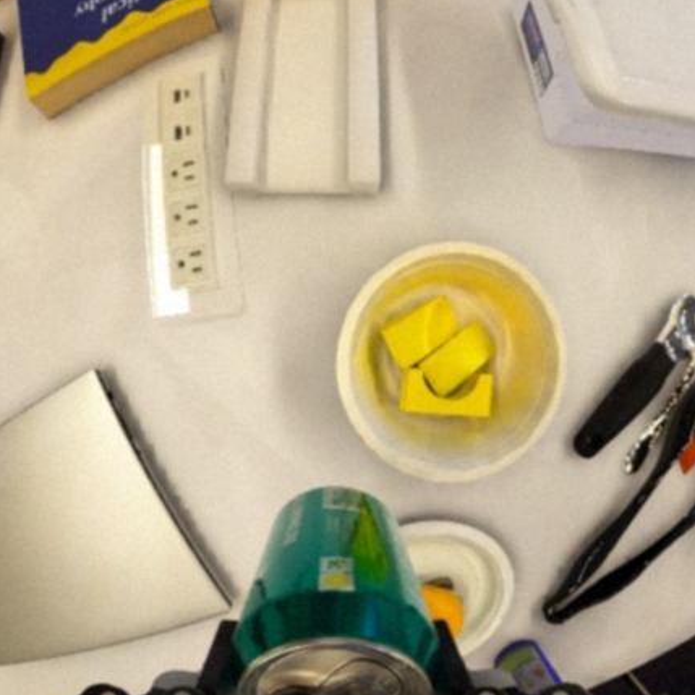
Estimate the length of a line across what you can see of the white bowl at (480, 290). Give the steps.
Actual size ≈ 15.4 cm
Opposite edges: (451, 241), (451, 482)
Size in the image = 482 - 241 = 241 px
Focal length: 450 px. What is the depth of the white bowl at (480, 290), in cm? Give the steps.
Distance from the camera = focal length · actual size / size in the image = 450 · 15.4 / 241 = 28.8 cm
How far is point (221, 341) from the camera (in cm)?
33.5
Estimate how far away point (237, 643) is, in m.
0.104
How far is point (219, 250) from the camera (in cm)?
33.7
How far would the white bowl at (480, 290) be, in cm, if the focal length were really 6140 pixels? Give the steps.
Distance from the camera = focal length · actual size / size in the image = 6140 · 15.4 / 241 = 392.3 cm
